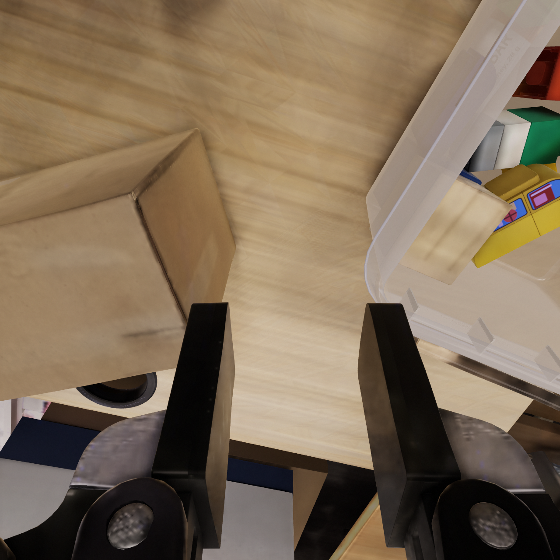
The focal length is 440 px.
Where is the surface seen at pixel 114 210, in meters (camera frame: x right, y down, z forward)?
(-0.078, -0.033, 0.207)

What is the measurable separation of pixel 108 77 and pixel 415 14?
0.225 meters

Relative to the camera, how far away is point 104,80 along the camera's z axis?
32.7 cm

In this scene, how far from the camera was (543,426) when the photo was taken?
0.662 m

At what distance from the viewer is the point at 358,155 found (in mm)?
352

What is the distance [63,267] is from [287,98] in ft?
0.675

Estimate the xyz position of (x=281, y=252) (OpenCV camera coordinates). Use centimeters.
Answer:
(0.1, -2.5, 39.6)

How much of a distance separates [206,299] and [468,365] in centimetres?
17.0

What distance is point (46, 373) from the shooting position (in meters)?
0.257

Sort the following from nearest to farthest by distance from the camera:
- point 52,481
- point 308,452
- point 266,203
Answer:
point 266,203 < point 308,452 < point 52,481

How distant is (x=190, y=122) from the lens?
341 millimetres

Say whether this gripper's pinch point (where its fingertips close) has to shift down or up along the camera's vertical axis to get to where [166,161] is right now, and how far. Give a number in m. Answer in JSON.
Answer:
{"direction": "up", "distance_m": 0.080}

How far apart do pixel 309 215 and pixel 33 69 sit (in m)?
0.237

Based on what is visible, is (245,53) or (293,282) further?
(293,282)

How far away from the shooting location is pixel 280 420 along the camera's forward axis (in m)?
0.504

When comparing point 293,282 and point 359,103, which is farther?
point 293,282

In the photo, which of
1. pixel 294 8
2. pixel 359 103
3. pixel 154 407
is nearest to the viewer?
pixel 294 8

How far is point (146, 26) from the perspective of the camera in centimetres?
30.9

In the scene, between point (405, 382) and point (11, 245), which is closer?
point (405, 382)

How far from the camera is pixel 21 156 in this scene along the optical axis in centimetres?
35.6

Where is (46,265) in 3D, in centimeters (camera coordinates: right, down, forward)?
(-11.9, -0.7, 22.2)

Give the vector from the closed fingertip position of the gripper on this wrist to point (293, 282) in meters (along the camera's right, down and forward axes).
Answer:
(0.009, -0.010, 0.318)

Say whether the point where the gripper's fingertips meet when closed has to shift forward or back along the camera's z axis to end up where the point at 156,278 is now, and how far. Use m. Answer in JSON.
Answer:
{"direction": "forward", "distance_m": 0.131}

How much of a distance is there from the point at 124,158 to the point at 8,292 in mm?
117

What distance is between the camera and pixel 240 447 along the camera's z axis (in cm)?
83.5

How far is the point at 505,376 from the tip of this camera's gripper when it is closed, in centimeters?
24.1

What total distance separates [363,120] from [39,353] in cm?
27.6
